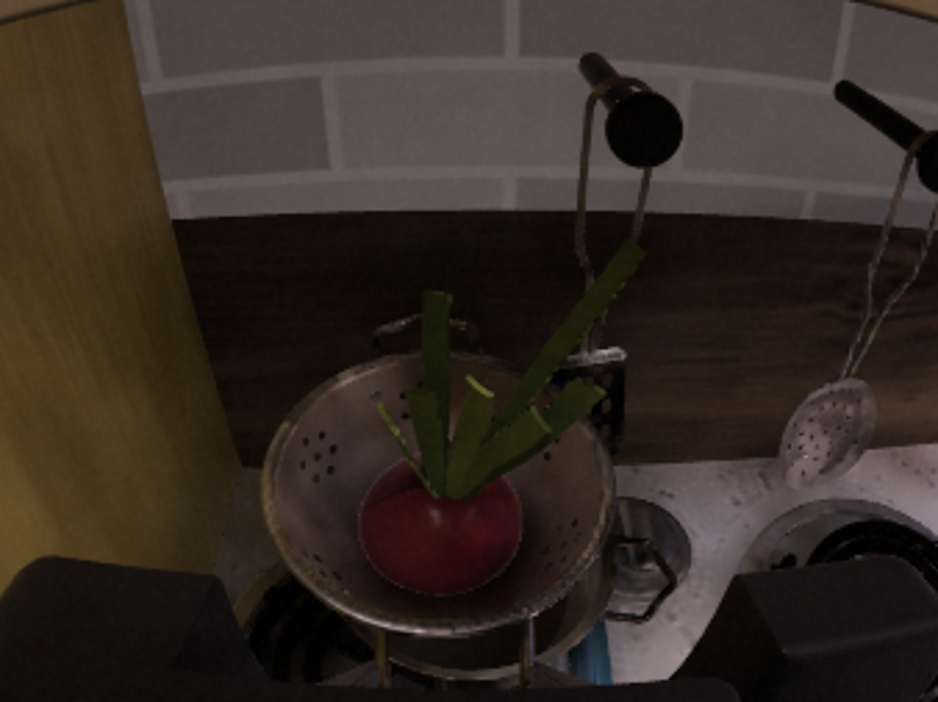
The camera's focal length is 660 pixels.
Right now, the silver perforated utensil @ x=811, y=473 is 16.0 cm from the gripper tips.
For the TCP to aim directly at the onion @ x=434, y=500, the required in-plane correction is 0.5 cm to the left and 2.3 cm up.
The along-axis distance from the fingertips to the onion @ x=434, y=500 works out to 4.3 cm.
